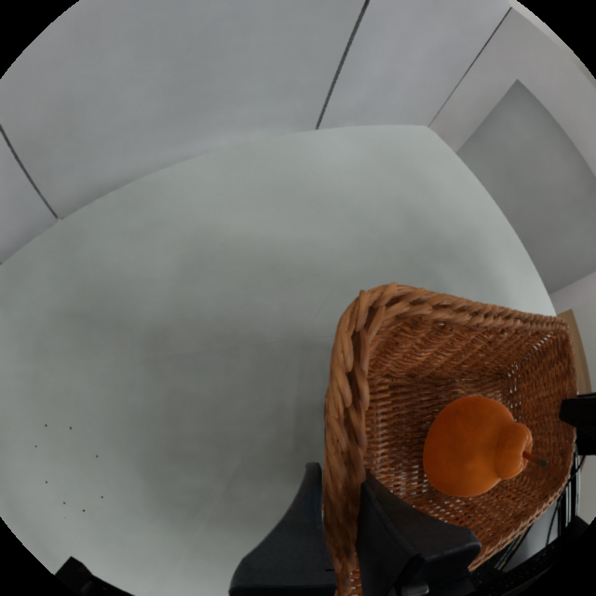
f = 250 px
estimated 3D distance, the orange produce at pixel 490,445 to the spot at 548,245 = 75.1 cm
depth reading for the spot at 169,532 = 13.2 cm
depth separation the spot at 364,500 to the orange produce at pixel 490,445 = 4.5 cm
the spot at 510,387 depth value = 21.1 cm
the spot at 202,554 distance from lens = 13.1 cm
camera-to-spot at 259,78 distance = 21.9 cm
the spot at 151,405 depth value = 17.1 cm
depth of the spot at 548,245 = 47.4 cm
